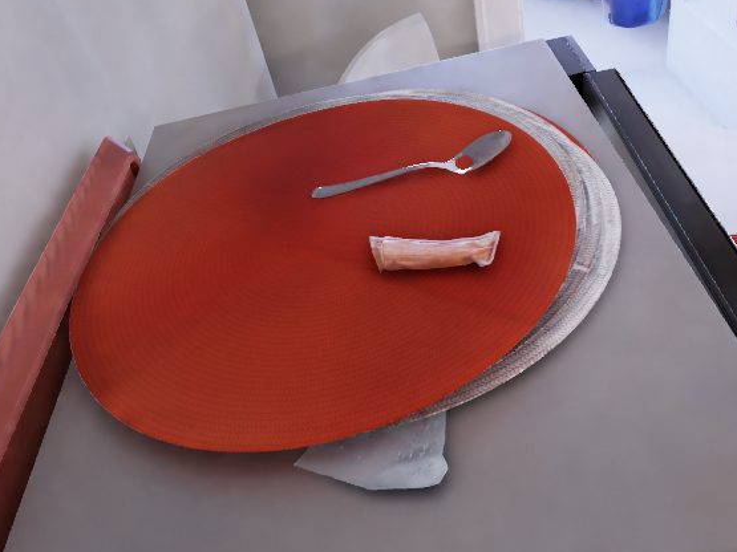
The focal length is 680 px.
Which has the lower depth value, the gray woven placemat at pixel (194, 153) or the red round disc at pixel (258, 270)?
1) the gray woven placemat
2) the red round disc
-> 2
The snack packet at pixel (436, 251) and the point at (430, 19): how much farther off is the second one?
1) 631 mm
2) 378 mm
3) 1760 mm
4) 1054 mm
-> 4
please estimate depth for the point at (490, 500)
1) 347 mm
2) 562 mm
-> 1
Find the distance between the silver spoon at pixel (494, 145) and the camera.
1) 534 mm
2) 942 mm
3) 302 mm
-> 1
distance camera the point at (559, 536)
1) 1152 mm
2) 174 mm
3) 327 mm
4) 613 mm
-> 3
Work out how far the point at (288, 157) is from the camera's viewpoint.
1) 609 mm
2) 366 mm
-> 1
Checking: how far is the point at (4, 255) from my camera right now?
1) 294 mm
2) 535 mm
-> 2
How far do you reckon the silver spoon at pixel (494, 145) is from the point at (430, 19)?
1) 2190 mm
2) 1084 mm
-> 2
